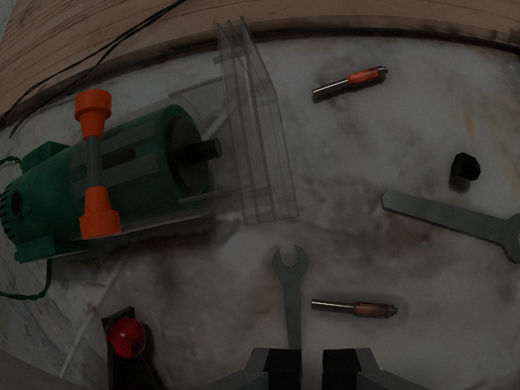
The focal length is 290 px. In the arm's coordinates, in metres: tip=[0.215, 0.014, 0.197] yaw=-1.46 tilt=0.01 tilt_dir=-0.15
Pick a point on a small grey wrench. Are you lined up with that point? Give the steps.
Small grey wrench: at (296, 273)
Spot straight below the gripper: (310, 287)
Error right in the picture ≈ -0.009 m
Error up in the picture ≈ 0.010 m
Picture right, in the arm's axes = (cos(yaw), sin(yaw)) = (cos(-1.46), sin(-1.46)) = (0.111, -0.994)
Picture up, in the arm's axes = (-sin(yaw), cos(yaw)) = (0.994, 0.111)
Move = error right · picture right + error up · picture up = -0.009 · (0.111, -0.994) + 0.010 · (0.994, 0.111) = (0.009, 0.010) m
Goal = tip + move = (0.215, 0.014) + (0.009, 0.010) = (0.224, 0.024) m
Distance to move = √(0.009² + 0.010²) = 0.013 m
Lined up (within 0.02 m)? 0.013 < 0.02, so yes
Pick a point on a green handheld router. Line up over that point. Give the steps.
Green handheld router: at (154, 139)
Spot straight below the gripper: (310, 287)
Error right in the picture ≈ -0.071 m
Error up in the picture ≈ 0.083 m
Picture right, in the arm's axes = (cos(yaw), sin(yaw)) = (cos(-1.46), sin(-1.46)) = (0.111, -0.994)
Picture up, in the arm's axes = (-sin(yaw), cos(yaw)) = (0.994, 0.111)
Move = error right · picture right + error up · picture up = -0.071 · (0.111, -0.994) + 0.083 · (0.994, 0.111) = (0.075, 0.080) m
Goal = tip + move = (0.215, 0.014) + (0.075, 0.080) = (0.290, 0.094) m
Distance to move = √(0.075² + 0.080²) = 0.110 m
Lined up already (within 0.02 m)? 0.110 ≥ 0.02, so no
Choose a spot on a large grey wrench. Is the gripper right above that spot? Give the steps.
Large grey wrench: at (511, 231)
Spot straight below the gripper: (310, 287)
Error right in the picture ≈ 0.160 m
Error up in the picture ≈ 0.037 m
Picture right, in the arm's axes = (cos(yaw), sin(yaw)) = (cos(-1.46), sin(-1.46)) = (0.111, -0.994)
Picture up, in the arm's axes = (-sin(yaw), cos(yaw)) = (0.994, 0.111)
Move = error right · picture right + error up · picture up = 0.160 · (0.111, -0.994) + 0.037 · (0.994, 0.111) = (0.055, -0.155) m
Goal = tip + move = (0.215, 0.014) + (0.055, -0.155) = (0.270, -0.141) m
Distance to move = √(0.055² + (-0.155)²) = 0.164 m
Lined up (within 0.02 m)? 0.164 ≥ 0.02, so no
